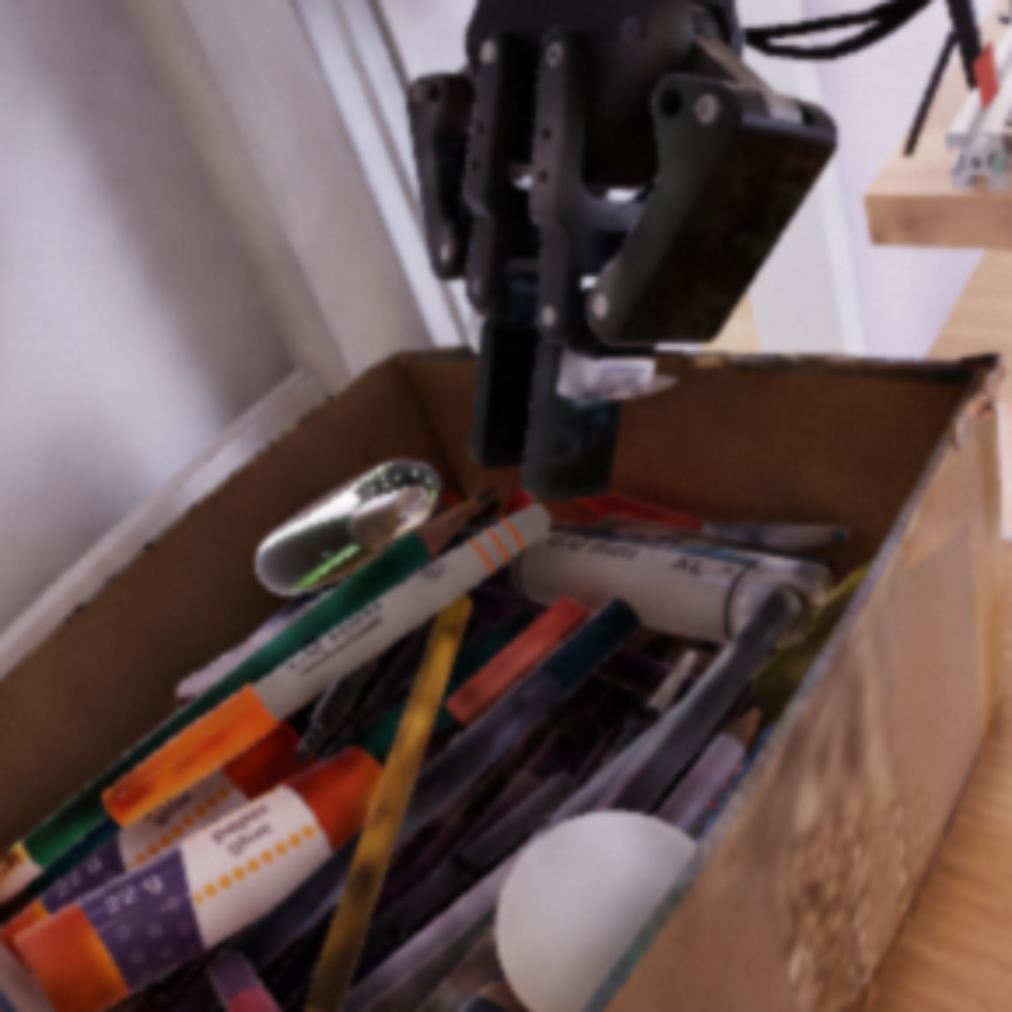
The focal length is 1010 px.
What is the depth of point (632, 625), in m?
0.259
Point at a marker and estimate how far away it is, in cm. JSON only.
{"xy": [278, 691], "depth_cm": 24.6}
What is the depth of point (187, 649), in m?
0.294
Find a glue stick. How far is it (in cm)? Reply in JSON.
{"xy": [173, 894], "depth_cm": 21.6}
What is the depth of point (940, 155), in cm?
62.5
